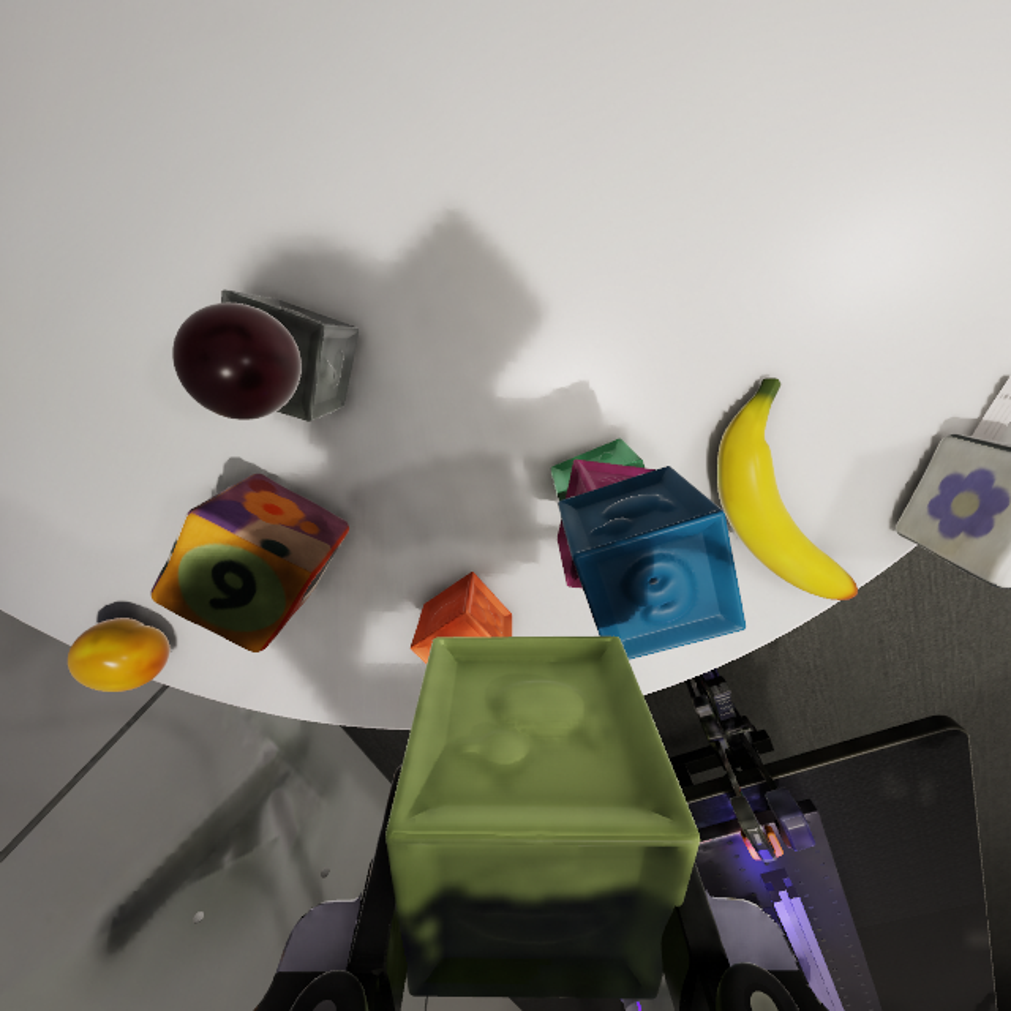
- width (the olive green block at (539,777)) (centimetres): 5.3
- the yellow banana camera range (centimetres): 27.2
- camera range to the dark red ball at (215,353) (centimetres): 18.1
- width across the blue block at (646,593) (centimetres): 5.4
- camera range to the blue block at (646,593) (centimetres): 15.9
